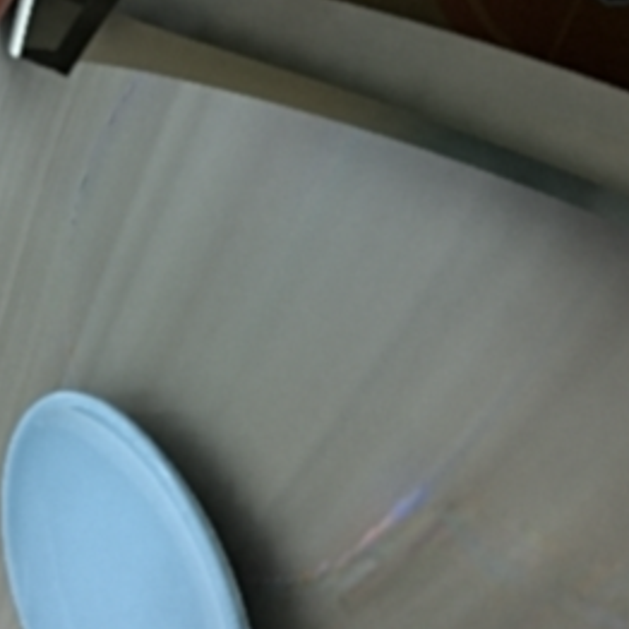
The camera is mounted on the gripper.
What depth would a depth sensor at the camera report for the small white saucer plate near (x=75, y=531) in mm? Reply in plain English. Looking through the camera, the small white saucer plate near (x=75, y=531) is about 129 mm away.
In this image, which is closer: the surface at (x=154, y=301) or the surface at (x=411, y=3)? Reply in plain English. Of the surface at (x=154, y=301) and the surface at (x=411, y=3), the lower depth value goes to the surface at (x=411, y=3).
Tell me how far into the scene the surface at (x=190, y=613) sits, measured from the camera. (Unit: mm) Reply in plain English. The surface at (x=190, y=613) has a depth from the camera of 104 mm.
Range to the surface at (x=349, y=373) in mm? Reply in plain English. Measured from the camera, the surface at (x=349, y=373) is 86 mm away.
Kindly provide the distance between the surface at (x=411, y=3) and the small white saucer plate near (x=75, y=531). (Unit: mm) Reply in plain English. From the surface at (x=411, y=3) to the small white saucer plate near (x=75, y=531) it is 125 mm.
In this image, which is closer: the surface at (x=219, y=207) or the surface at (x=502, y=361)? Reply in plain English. Looking at the surface at (x=219, y=207) and the surface at (x=502, y=361), what sits nearer the lens is the surface at (x=502, y=361).
